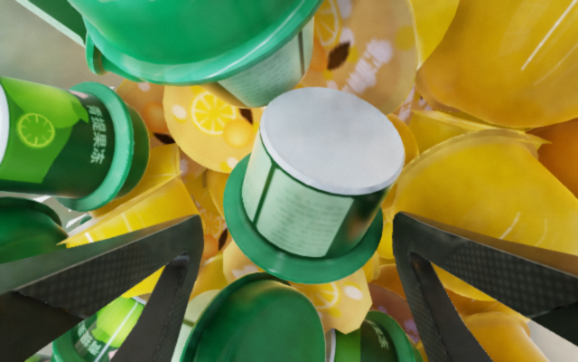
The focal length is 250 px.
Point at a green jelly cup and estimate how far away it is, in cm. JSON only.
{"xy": [323, 213], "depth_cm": 6.2}
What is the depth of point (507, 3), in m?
0.073
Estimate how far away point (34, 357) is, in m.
0.136
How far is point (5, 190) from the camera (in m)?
0.090
